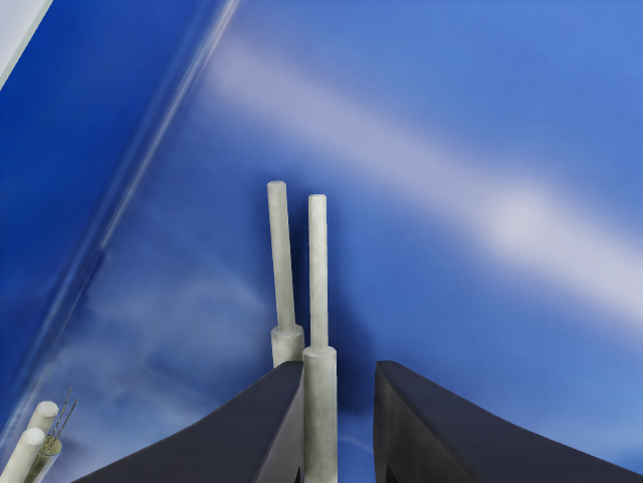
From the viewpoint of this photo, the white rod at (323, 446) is 7 cm away.
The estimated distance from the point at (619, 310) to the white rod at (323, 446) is 5 cm.
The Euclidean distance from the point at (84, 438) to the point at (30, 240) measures 4 cm.
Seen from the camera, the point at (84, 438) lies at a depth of 9 cm.
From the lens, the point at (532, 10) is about 7 cm away.
